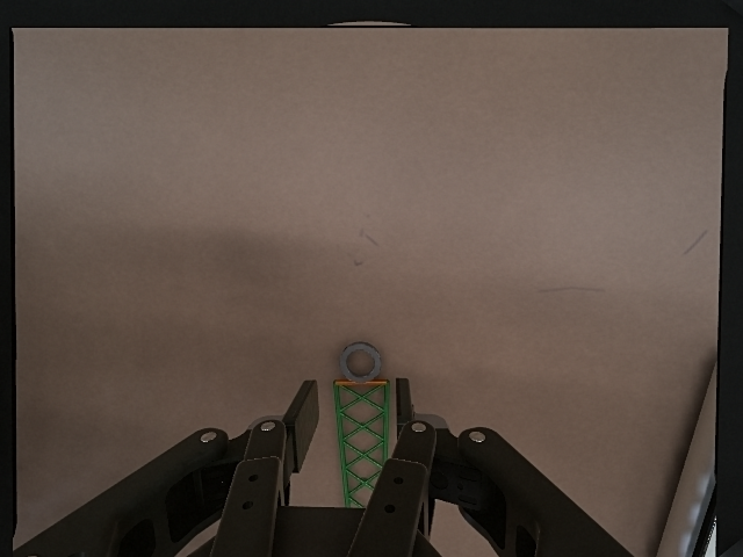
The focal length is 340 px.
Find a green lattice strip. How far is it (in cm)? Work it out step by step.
Position in the image: (356, 378)
Endpoints: (336, 424), (388, 424)
Size in the image = 388 - 336 = 52 px
True size ≈ 3.5 cm
Distance from the camera = focal length * true size / size in the image = 340 * 3.5 / 52 = 22.9 cm
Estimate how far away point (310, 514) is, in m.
0.09
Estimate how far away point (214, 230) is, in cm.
21.5
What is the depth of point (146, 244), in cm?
21.9
